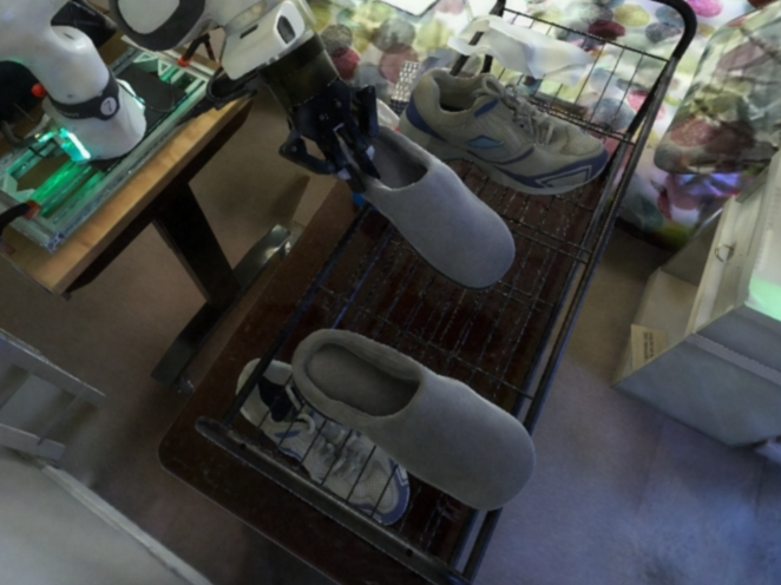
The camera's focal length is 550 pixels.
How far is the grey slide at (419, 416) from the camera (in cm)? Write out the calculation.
Real size ≈ 26.0 cm
Opposite edges: (302, 342), (526, 485)
Size in the image = √((526 - 302)² + (485 - 342)²) = 266 px
Depth = focal length × real size / size in the image = 550 × 26.0 / 266 = 53.8 cm
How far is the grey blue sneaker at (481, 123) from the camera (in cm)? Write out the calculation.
Real size ≈ 25.6 cm
Opposite edges: (411, 92), (596, 175)
Size in the image = √((596 - 411)² + (175 - 92)²) = 203 px
Depth = focal length × real size / size in the image = 550 × 25.6 / 203 = 69.4 cm
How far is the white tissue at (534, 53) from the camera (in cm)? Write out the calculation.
Real size ≈ 19.9 cm
Opposite edges: (464, 30), (585, 70)
Size in the image = √((585 - 464)² + (70 - 30)²) = 127 px
Depth = focal length × real size / size in the image = 550 × 19.9 / 127 = 86.2 cm
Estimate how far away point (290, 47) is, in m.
0.55
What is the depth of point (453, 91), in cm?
73.4
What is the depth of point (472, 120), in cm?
68.7
